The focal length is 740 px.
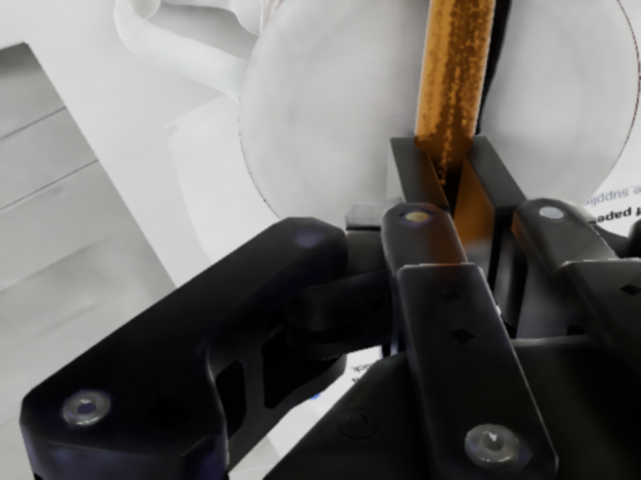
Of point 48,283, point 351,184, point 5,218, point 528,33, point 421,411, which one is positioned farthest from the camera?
point 48,283

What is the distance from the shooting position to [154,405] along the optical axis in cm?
8.5

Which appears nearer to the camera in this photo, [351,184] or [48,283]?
[351,184]

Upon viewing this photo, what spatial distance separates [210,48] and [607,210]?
192mm

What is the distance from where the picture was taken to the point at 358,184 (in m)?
0.182

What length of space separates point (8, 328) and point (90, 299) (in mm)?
48

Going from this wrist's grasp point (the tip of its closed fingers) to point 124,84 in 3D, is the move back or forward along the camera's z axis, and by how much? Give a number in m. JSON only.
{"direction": "forward", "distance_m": 0.095}

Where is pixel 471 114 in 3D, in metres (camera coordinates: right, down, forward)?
(0.030, -0.025, 0.149)

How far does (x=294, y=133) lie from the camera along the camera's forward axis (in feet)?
0.565

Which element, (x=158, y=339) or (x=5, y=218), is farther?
(x=5, y=218)

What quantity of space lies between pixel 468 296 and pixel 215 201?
0.700 ft

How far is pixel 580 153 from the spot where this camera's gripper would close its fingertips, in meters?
0.037

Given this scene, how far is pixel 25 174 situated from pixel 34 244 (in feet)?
0.130

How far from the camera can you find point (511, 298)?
131 millimetres

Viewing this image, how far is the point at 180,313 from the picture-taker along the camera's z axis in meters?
0.100

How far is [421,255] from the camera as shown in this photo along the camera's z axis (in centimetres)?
11.3

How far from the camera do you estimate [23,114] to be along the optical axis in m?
0.354

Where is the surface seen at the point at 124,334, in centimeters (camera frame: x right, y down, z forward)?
(-2.5, 1.2, 9.6)

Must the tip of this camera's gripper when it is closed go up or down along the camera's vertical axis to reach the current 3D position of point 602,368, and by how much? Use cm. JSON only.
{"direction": "down", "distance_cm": 3.1}

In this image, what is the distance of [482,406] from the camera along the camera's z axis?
7.8 cm

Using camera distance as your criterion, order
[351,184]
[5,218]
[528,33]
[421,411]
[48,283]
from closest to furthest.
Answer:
[421,411], [528,33], [351,184], [5,218], [48,283]

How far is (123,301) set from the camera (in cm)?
44.4

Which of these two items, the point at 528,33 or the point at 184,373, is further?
the point at 528,33

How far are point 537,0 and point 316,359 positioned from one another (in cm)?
8.7

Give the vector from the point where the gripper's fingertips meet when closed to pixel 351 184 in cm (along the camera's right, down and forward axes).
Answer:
(-1.9, 0.1, 1.2)

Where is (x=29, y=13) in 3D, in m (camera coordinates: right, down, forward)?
(-0.097, -0.076, 0.248)
